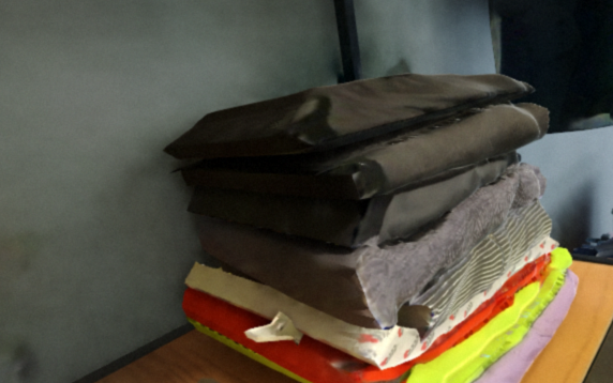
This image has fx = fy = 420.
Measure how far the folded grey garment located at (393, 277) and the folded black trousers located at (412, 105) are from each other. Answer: ~0.116 meters
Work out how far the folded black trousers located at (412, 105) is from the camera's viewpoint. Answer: ~0.271 meters
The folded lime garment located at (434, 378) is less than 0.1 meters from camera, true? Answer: Nope
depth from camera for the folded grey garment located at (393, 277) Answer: ~0.213 meters
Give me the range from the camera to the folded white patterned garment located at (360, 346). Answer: ~0.238 meters
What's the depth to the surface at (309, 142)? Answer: ~0.224 meters
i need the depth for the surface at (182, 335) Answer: ~0.406 meters
